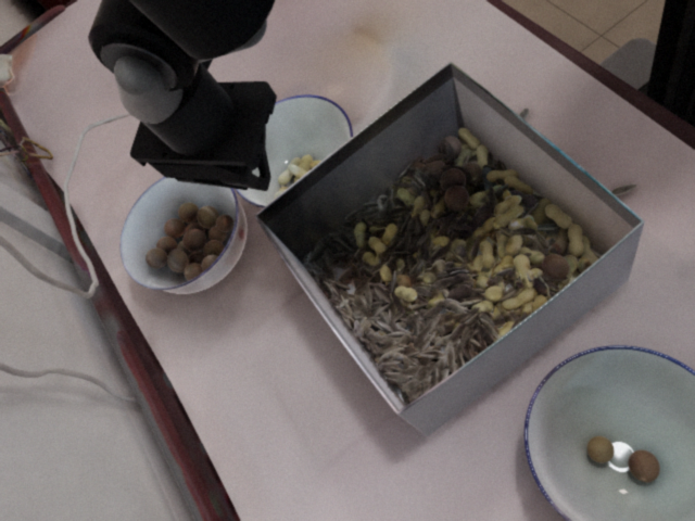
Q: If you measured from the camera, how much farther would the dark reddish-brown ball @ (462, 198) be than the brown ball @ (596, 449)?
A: 103 mm
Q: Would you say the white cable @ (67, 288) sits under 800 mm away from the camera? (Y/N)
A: Y
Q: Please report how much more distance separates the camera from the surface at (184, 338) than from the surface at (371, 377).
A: 196 mm
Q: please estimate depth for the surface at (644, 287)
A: 520 mm
